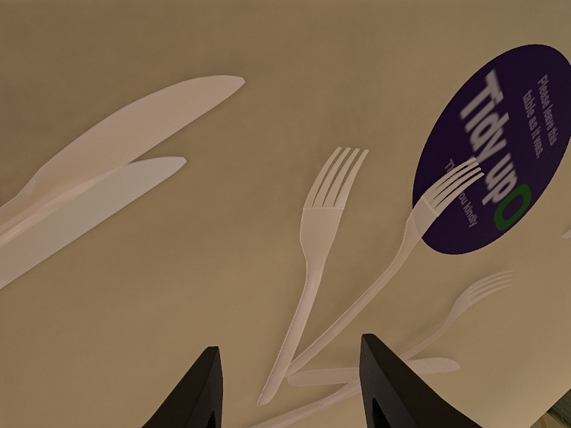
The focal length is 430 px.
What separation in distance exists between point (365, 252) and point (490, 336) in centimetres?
17.9

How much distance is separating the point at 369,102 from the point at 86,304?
138 millimetres

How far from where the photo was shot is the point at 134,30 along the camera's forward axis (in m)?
0.13

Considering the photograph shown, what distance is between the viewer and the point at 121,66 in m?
0.13

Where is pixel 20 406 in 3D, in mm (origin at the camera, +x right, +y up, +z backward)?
(-104, -76, -170)

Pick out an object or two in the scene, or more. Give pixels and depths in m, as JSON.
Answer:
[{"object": "white knife", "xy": [59, 230], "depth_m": 0.144}, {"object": "white fork", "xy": [413, 223], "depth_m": 0.225}]

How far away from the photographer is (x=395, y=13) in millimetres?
167

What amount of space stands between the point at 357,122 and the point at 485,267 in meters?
0.16

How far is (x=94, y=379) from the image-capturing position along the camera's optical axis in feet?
0.59

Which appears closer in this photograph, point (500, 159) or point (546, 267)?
point (500, 159)

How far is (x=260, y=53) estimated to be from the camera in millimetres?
150

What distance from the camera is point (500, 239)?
0.912 ft

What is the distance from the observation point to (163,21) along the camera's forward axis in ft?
0.43

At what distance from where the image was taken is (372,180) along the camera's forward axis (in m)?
0.20

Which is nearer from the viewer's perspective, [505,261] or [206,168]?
[206,168]

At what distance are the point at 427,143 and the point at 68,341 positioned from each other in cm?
17.8

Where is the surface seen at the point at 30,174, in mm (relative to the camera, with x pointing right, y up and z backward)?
(-79, 12, -134)
